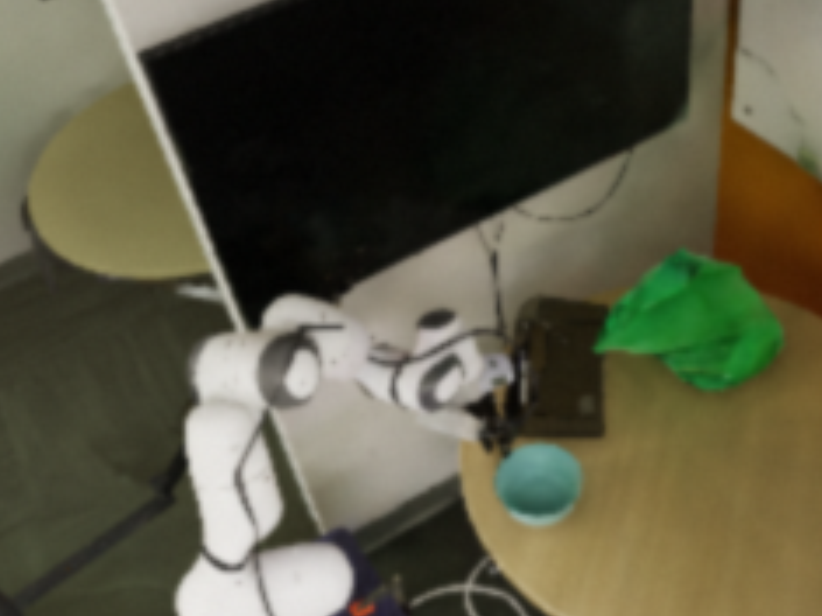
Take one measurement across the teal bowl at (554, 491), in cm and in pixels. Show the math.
Actual size ≈ 17.1 cm
Edges: (493, 484), (580, 484)
Size in pixels = 580 − 493 = 87 px
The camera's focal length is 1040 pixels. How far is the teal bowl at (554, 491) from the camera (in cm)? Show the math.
Depth = focal length × actual size / size in pixels = 1040 × 17.1 / 87 = 204.4 cm
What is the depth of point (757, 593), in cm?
184.5
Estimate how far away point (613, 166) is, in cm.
249.7
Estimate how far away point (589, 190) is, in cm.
250.2
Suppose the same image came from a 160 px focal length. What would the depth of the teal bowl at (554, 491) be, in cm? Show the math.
Depth = focal length × actual size / size in pixels = 160 × 17.1 / 87 = 31.4 cm
